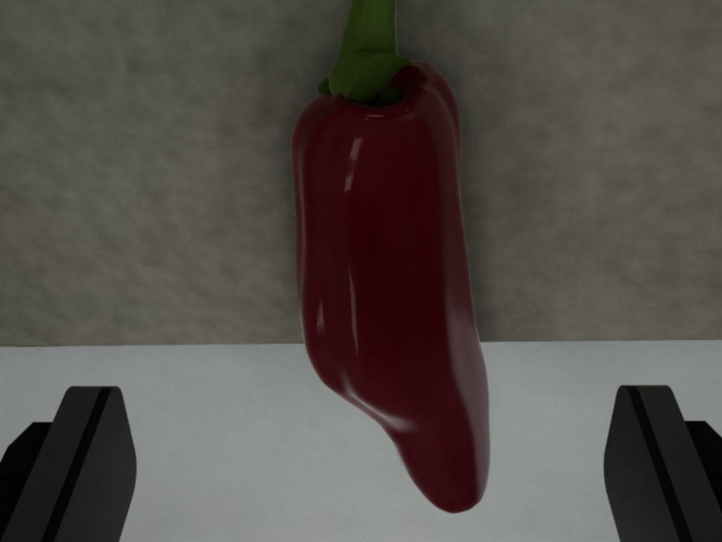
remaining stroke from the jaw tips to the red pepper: 0.051 m.
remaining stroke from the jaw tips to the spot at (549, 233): 0.088 m.
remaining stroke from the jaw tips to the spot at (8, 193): 0.088 m.
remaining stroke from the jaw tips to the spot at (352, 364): 0.050 m.
